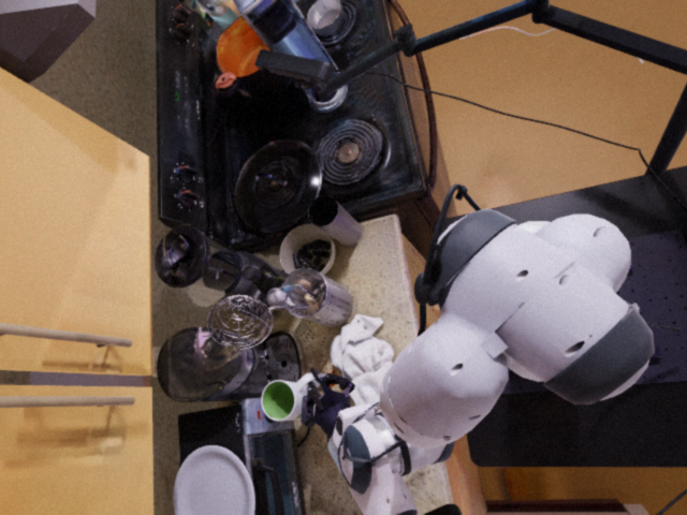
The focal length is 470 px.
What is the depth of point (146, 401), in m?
0.728
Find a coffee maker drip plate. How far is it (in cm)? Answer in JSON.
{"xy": [269, 364], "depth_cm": 129.2}
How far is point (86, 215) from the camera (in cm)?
71.4
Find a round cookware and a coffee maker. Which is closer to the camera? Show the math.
Round cookware: at (281, 195), depth ≈ 130.8 cm
Coffee maker: at (231, 367), depth ≈ 100.5 cm
Compare the depths: 100.5 < 130.8
Closer to the camera: coffee maker
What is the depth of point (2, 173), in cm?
60.6
